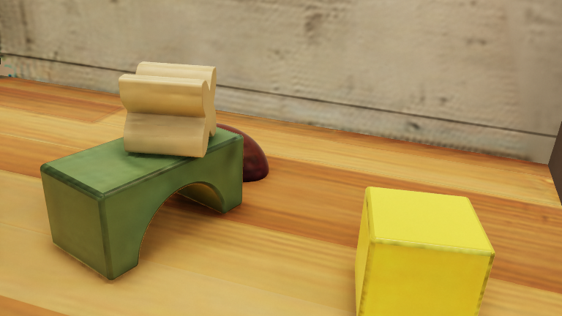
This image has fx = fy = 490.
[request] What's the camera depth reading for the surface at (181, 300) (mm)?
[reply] 137 mm
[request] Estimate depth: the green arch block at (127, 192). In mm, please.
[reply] 137 mm
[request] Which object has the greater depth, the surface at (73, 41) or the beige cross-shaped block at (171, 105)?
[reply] The surface at (73, 41)
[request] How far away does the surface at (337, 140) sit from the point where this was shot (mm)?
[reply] 253 mm
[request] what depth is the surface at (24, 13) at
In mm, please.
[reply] 297 mm
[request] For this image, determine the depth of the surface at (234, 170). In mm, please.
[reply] 176 mm
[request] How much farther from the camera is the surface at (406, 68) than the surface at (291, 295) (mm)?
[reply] 101 mm
